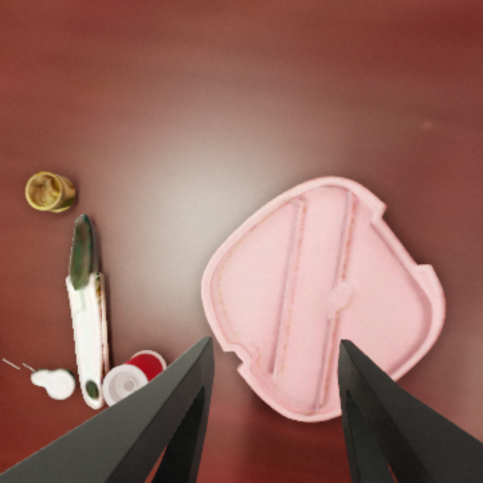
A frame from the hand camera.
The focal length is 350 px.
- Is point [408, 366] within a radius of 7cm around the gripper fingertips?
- No
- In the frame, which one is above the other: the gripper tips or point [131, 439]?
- The gripper tips
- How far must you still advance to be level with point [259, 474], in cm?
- 3.4cm
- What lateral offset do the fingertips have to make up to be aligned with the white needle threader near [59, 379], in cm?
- 12.2cm to the left
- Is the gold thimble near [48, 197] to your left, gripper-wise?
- Yes
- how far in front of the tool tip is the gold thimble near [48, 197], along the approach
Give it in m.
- 0.102m
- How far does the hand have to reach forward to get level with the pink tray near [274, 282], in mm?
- 78mm
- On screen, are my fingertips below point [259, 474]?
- No
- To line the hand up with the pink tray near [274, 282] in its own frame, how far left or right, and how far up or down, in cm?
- 0.2cm to the left, then 2.1cm down
